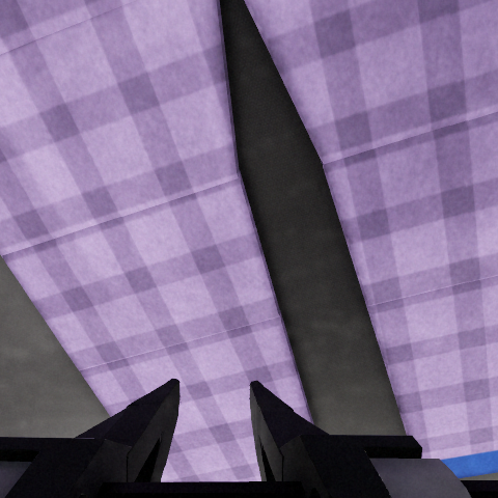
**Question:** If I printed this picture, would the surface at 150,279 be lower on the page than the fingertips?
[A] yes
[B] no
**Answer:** [B]

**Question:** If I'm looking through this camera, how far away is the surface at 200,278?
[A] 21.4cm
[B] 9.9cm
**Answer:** [A]

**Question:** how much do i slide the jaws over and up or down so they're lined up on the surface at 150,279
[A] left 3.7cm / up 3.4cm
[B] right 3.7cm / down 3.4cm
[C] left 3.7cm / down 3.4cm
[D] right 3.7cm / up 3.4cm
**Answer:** [A]

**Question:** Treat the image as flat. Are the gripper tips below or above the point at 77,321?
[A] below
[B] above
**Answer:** [A]

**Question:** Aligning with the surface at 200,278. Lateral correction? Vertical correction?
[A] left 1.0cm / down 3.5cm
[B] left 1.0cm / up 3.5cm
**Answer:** [B]

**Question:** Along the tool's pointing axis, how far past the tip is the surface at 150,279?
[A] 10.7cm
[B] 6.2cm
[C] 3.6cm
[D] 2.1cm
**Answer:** [B]

